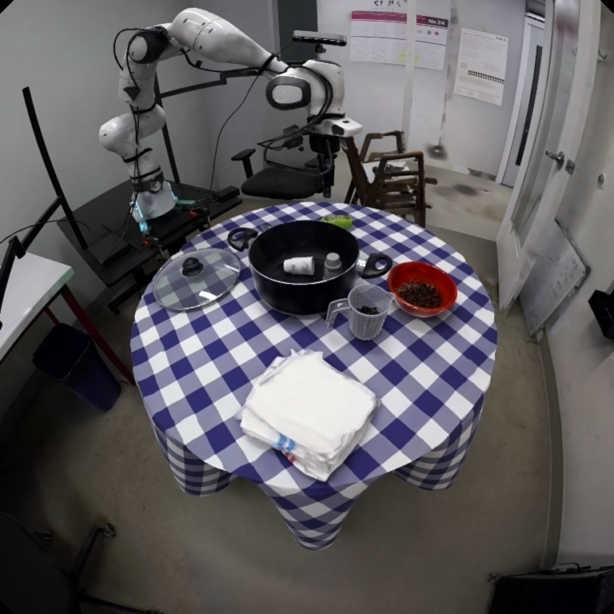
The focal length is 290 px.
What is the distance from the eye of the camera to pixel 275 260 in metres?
0.754

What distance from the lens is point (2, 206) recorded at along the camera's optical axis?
2.820ft

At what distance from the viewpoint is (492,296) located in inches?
66.38

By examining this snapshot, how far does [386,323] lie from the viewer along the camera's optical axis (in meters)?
0.609

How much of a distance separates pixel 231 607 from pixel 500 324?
196.5cm

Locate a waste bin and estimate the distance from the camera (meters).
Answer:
(68, 345), 1.179 meters

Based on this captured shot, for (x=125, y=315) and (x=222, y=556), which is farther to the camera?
(x=125, y=315)

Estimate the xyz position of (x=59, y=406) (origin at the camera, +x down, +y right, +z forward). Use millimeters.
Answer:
(574, -1427, 1192)

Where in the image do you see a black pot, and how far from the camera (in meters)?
[288, 291], 0.563 meters

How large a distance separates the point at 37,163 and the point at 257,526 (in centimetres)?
208.0

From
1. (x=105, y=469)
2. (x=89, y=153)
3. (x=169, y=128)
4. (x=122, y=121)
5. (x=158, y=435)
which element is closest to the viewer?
(x=158, y=435)

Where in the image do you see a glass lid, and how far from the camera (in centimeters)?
[218, 272], 71.3 centimeters

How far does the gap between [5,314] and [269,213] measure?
1.093 m

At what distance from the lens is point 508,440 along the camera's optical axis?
3.387ft

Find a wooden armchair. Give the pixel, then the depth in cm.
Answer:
(373, 174), 181.2 cm

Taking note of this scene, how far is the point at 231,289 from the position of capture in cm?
70.5

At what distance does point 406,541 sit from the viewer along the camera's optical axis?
0.807m

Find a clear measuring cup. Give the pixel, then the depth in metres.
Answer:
(372, 325), 0.538 metres

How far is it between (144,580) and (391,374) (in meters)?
1.257

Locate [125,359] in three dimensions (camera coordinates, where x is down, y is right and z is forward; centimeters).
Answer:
(30.0, -104.3, 143.7)

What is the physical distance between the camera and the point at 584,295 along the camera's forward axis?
0.985 metres

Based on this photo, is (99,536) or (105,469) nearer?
(99,536)
